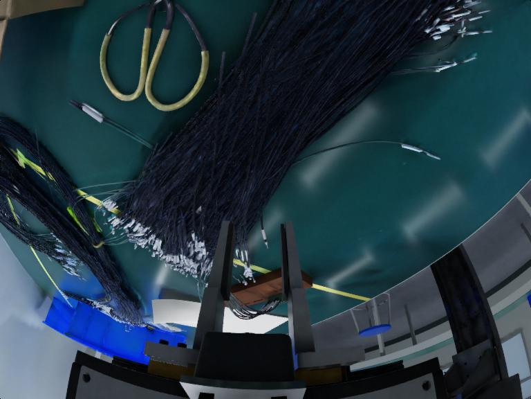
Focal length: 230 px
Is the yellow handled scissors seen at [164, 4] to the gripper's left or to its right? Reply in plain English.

Going by the photo, left.

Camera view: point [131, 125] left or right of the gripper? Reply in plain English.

Left, that's it.

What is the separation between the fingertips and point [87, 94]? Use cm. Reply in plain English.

That's about 17.6 cm.

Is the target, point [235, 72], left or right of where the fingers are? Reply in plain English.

My answer: left.

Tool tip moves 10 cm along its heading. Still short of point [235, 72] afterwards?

nope

